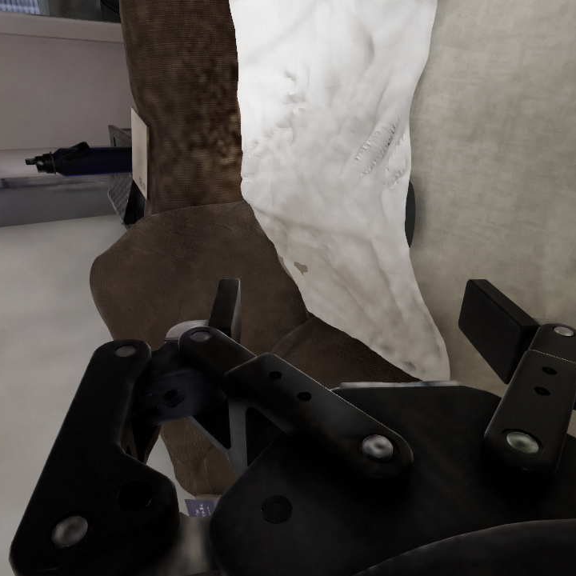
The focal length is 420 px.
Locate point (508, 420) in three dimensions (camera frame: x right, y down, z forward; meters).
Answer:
(0.042, 0.025, 0.079)

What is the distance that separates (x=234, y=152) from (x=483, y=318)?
0.917m

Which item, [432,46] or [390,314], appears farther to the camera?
[390,314]

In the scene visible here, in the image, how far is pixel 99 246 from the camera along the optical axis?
1.717 meters

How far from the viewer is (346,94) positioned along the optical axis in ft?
0.793

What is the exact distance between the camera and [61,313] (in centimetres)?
123.2

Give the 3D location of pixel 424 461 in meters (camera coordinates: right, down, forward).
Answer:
(0.025, 0.032, 0.079)

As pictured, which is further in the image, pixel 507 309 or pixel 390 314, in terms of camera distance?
pixel 390 314

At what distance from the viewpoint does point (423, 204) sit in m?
0.242

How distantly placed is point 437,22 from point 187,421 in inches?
22.22

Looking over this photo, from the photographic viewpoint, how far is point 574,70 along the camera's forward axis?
16.5cm

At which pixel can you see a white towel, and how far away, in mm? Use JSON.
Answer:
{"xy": [353, 133], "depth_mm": 240}

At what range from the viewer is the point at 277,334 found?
0.592 meters

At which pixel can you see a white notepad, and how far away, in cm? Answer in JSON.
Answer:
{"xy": [142, 142], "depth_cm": 98.6}

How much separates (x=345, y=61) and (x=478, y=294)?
16.8 centimetres

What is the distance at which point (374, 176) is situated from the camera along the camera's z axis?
224 mm

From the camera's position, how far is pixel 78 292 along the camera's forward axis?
1.351 m

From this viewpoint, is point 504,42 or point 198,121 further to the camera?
point 198,121

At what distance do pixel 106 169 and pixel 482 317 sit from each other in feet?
4.671

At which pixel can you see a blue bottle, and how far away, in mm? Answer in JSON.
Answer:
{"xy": [74, 158], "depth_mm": 1282}
